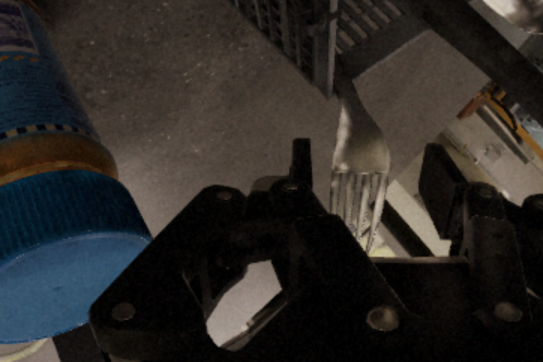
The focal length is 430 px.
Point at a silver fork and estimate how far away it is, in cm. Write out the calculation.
Pixel: (366, 141)
Edges: (333, 150), (389, 151)
Size in the image = √((389 − 333)² + (151 − 150)²) = 56 px
Physical size ≈ 2.2 cm
Distance = focal length × physical size / size in the image = 430 × 2.2 / 56 = 16.9 cm
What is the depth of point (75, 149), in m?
0.116
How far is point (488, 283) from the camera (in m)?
0.081
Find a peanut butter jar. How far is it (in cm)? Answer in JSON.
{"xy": [27, 110], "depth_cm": 10.9}
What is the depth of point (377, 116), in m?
0.655
